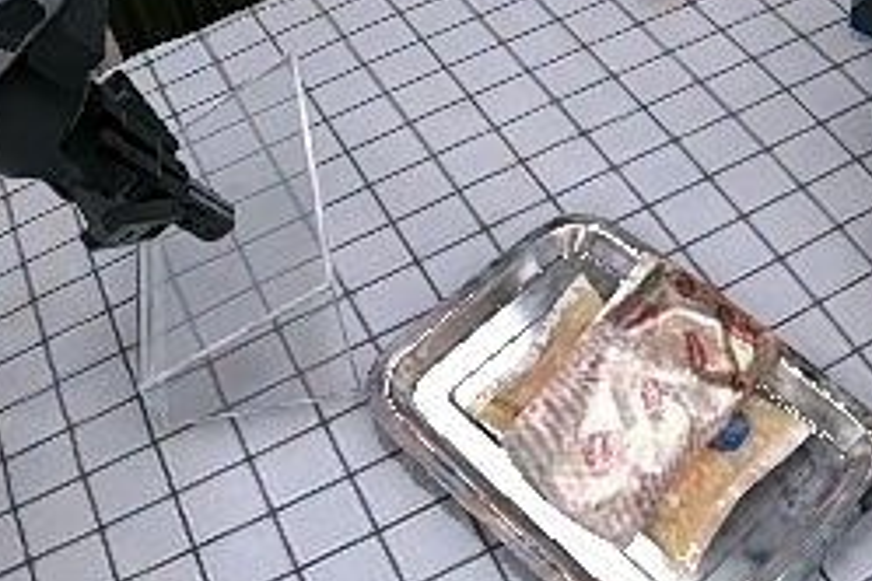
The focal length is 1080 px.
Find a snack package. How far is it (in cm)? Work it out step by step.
Position in the image: (660, 351)
Endpoints: (571, 348), (699, 449)
Apparent span = sqrt((699 - 571)^2 + (449 - 348)^2) = 163 px
Actual span ≈ 8.4 cm
Depth = focal length * actual span / apparent span = 1080 * 8.4 / 163 = 55.7 cm
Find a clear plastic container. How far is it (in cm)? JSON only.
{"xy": [239, 351], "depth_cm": 58.3}
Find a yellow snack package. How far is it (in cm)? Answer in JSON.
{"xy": [709, 495], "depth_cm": 50.6}
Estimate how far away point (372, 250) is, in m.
0.674
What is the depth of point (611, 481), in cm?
50.2
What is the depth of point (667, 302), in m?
0.544
